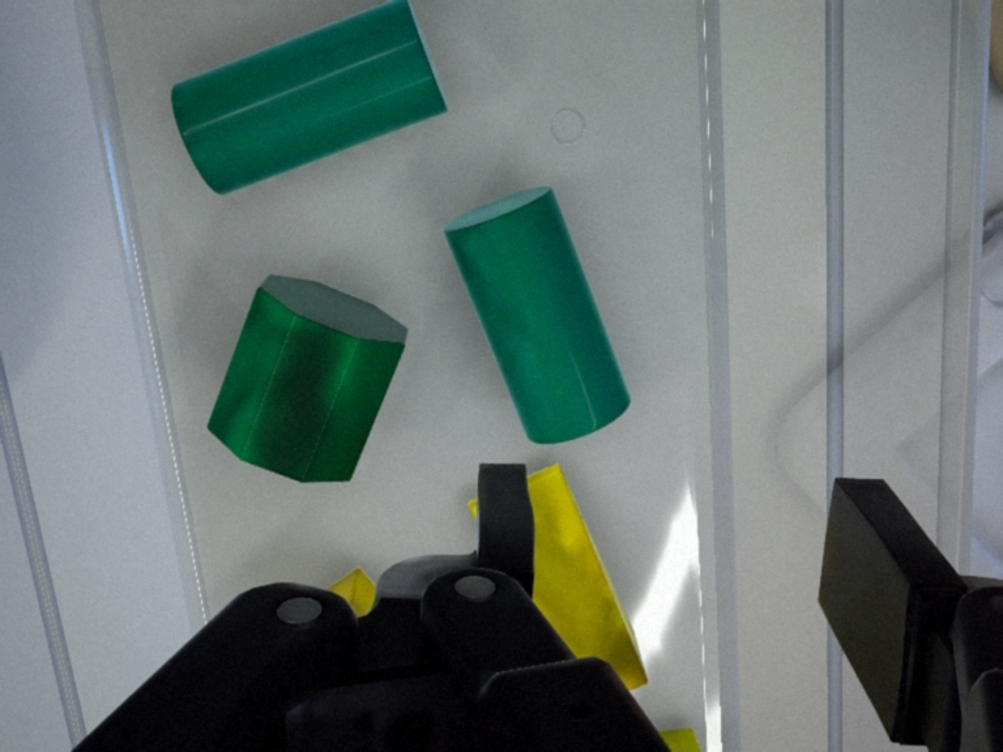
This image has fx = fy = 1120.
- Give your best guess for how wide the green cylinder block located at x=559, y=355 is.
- 0.029 meters
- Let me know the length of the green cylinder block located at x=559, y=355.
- 0.063 meters
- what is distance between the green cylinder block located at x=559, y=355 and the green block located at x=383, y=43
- 0.085 meters
